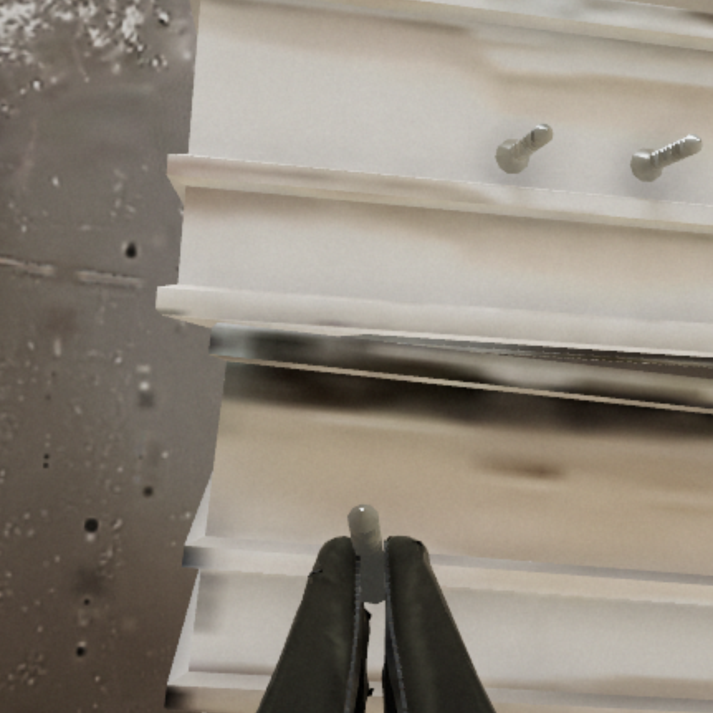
Q: distance between the silver screw near 646,164 and the spot at 427,141? Answer in cm. Leave out the unit. 4.7
Q: distance between the spot at 265,227 and the spot at 487,482? Answer in cm. Leave out the unit. 7.0
Q: distance between the spot at 578,316 and the spot at 632,526? Answer in cm. Leave out the unit. 4.6
